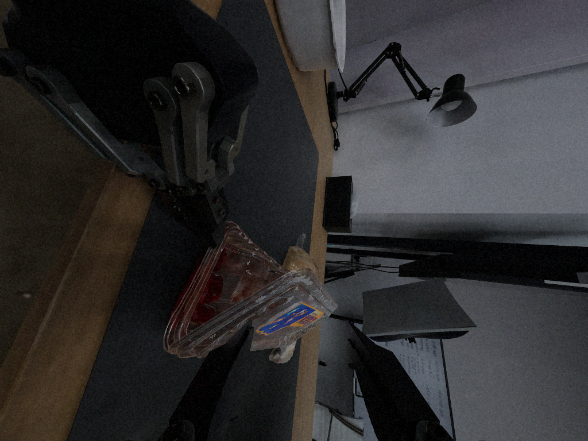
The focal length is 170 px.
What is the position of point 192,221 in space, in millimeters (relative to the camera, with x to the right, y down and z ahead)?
(-64, 1, 109)

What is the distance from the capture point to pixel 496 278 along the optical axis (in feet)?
1.555

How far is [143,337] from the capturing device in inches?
4.65

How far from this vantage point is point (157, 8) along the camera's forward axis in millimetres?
45

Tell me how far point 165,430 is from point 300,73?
1.740ft

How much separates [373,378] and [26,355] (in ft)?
0.512

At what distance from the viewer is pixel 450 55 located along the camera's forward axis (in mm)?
732

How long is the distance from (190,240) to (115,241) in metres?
0.047

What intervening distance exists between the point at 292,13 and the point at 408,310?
5.716 ft

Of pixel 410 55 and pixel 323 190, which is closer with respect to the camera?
pixel 323 190

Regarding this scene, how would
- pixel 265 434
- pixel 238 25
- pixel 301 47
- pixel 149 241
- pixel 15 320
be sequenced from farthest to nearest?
1. pixel 15 320
2. pixel 301 47
3. pixel 265 434
4. pixel 238 25
5. pixel 149 241

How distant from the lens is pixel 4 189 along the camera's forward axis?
455 millimetres

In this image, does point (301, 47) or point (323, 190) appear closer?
point (301, 47)

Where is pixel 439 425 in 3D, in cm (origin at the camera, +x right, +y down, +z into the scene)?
(4.1, 5.8, 4.9)

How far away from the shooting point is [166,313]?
131 millimetres

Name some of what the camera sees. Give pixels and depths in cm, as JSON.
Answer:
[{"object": "black desk lamp", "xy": [332, 96], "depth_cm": 67.4}, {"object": "black tissue box", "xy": [338, 215], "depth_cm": 62.4}]

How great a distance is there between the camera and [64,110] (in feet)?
0.225

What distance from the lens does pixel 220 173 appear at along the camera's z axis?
3.62 inches
